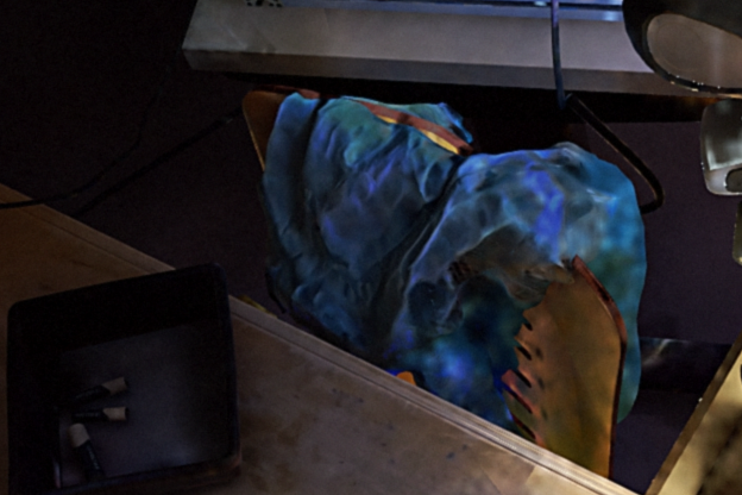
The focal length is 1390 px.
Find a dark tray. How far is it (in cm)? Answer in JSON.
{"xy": [174, 313], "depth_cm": 109.3}
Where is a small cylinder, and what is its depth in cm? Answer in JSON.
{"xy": [87, 452], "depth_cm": 104.3}
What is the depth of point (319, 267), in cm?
115.9
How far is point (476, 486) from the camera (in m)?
1.008
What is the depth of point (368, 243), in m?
1.125
